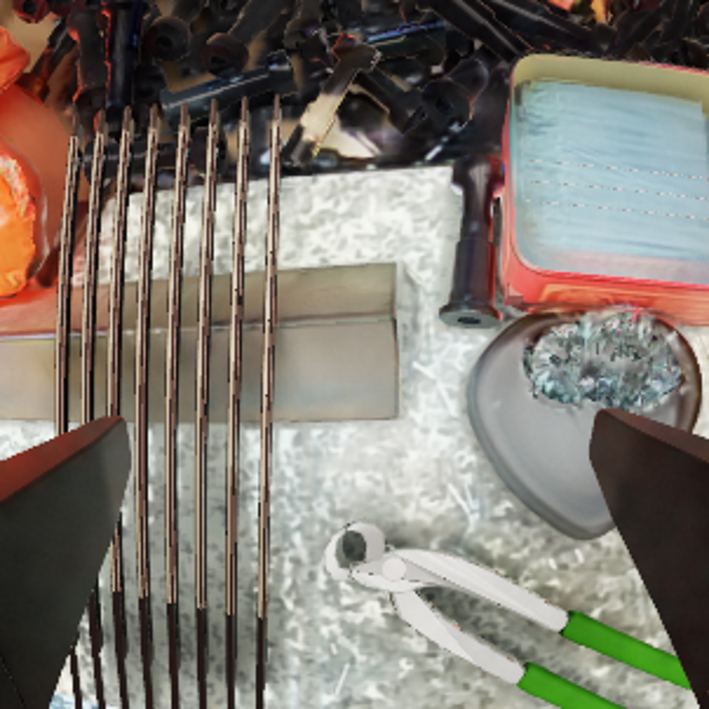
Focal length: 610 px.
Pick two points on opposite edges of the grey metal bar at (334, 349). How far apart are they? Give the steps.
Actual size ≈ 6.8 cm
Opposite edges: (331, 265), (338, 422)
Size in the image = √((338 − 331)² + (422 − 265)²) = 157 px
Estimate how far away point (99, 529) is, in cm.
9.0
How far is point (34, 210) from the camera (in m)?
0.254
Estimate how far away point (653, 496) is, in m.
0.082
